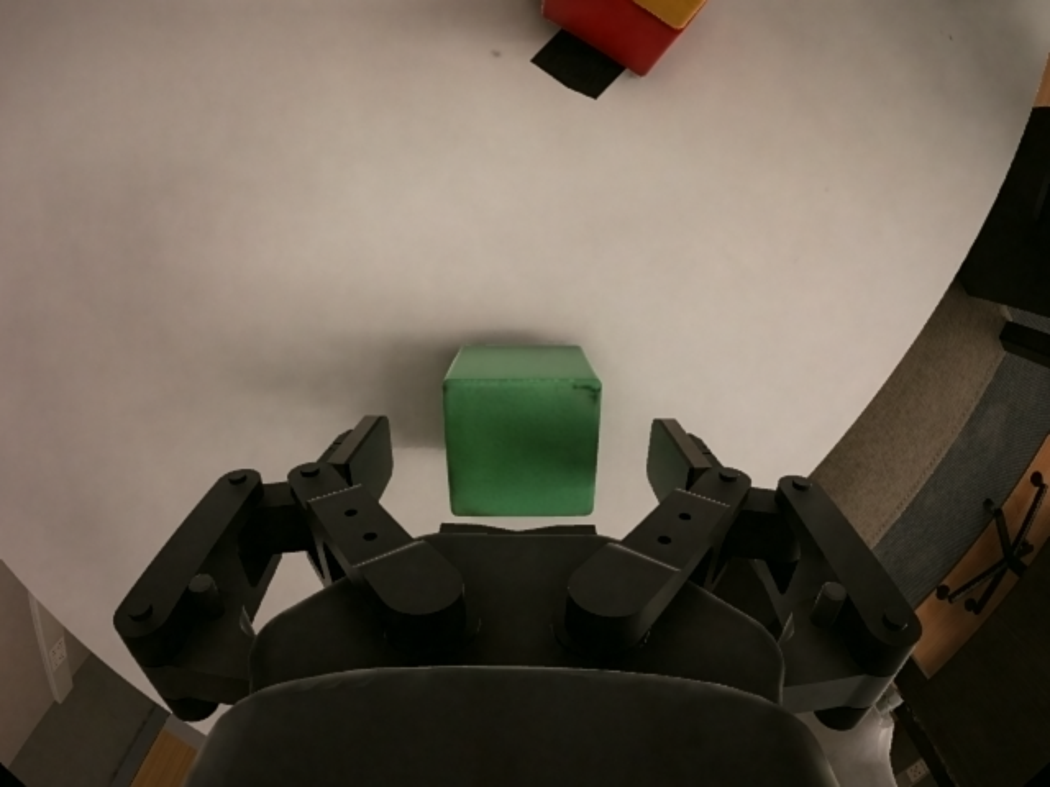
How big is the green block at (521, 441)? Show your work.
True span ≈ 6.1 cm
Edge pixels: (521, 344), (521, 516)
Apparent span = 516 − 344 = 172 px
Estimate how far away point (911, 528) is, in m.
1.017
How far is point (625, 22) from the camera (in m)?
0.111
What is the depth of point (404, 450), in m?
0.193
